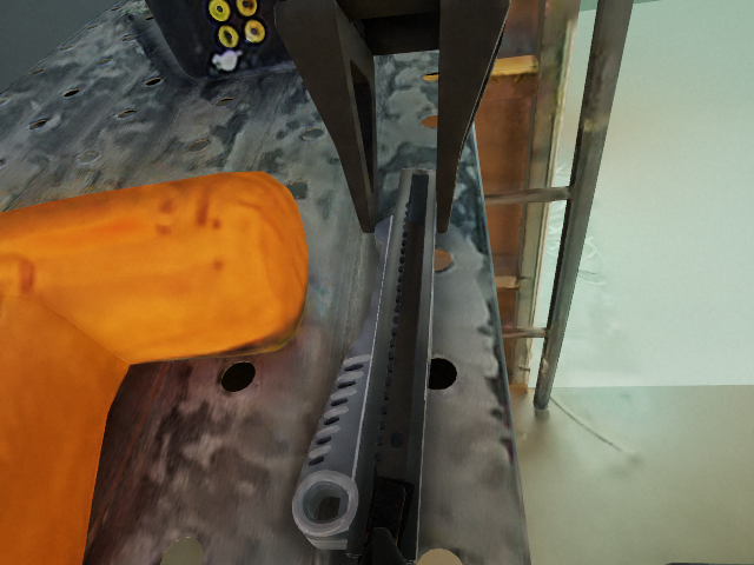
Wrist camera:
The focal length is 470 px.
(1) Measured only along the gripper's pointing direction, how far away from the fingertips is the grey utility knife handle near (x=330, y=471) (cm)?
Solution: 2.4 centimetres
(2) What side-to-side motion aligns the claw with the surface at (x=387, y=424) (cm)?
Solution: Right 0.3 centimetres
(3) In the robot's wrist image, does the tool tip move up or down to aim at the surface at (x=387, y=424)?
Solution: Up
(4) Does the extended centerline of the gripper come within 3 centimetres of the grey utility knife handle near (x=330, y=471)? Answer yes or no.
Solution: Yes
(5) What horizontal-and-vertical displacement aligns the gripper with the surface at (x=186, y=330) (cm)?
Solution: Left 5.4 centimetres, up 3.7 centimetres
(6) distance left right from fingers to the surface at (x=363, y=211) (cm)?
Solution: Left 0.4 centimetres
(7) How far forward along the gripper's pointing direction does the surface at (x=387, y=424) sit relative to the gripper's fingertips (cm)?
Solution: 3.3 centimetres
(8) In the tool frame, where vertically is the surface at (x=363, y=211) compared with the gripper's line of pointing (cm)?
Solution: Up 6.6 centimetres
